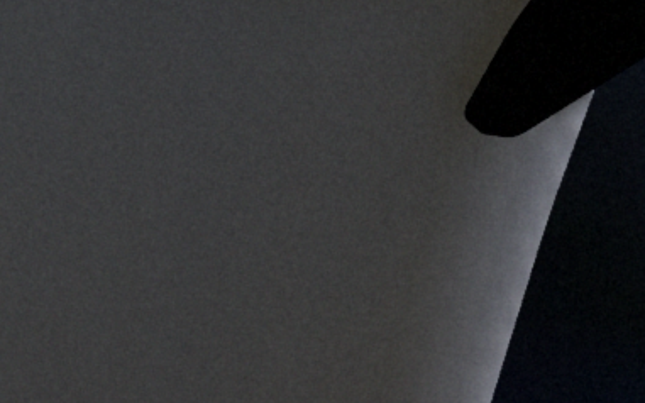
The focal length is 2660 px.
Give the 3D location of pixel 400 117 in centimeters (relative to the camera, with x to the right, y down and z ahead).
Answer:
(1.0, -1.1, 35.1)

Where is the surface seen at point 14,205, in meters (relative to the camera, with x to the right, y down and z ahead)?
(-0.043, 0.001, 0.370)

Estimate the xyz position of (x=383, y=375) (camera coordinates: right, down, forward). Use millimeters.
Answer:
(9, 25, 383)

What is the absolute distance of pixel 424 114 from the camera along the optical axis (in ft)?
1.16

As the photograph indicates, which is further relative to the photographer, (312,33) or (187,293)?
(187,293)

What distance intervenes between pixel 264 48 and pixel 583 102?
6.8 centimetres

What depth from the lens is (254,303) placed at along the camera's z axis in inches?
14.44

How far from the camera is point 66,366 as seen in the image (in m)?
0.38

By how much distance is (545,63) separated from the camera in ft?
1.12

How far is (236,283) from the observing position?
36.5 cm

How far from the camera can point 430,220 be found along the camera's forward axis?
14.44 inches

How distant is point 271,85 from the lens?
343 millimetres

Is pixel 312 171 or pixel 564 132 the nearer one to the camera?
pixel 312 171

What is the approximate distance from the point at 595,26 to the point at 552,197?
0.07 meters

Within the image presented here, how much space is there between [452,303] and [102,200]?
55mm

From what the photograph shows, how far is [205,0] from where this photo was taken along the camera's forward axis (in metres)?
0.34

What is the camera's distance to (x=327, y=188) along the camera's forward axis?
1.166 ft

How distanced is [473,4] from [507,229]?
0.05 metres
